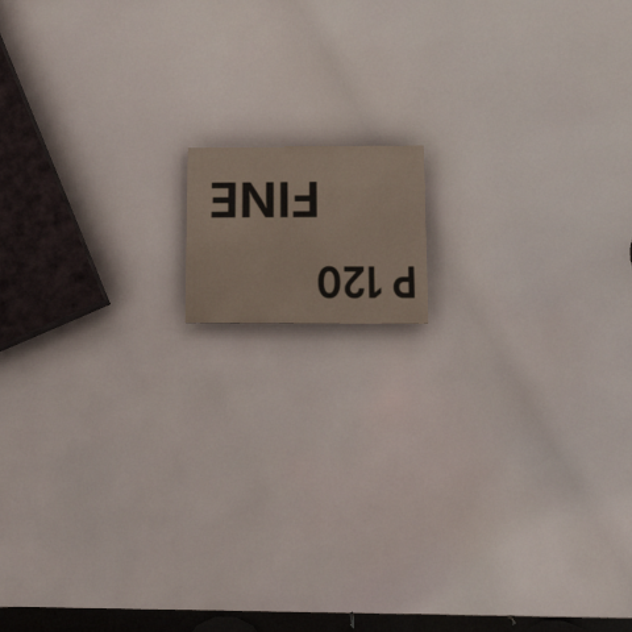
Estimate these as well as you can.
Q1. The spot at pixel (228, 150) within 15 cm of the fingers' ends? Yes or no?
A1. Yes.

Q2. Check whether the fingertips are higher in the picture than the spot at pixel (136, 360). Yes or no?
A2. Yes.

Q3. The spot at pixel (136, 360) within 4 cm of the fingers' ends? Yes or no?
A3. No.

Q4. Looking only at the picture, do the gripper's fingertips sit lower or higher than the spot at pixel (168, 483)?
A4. Higher.

